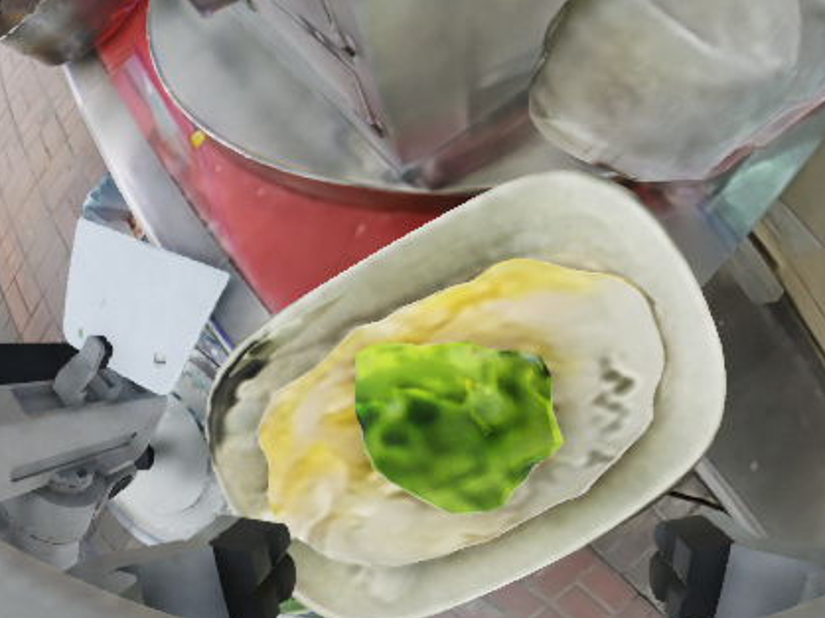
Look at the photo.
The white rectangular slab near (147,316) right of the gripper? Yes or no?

no

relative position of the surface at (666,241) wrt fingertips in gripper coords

The fingertips need to go 2.8 in right, 3.1 in up and 2.7 in forward.

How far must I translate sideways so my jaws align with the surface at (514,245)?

From here, 0.6 in right.

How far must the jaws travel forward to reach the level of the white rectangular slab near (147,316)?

I'd say 5.8 in.

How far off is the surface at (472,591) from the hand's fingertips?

3.2 in in a straight line.

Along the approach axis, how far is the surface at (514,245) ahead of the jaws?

Close to 3.3 in.

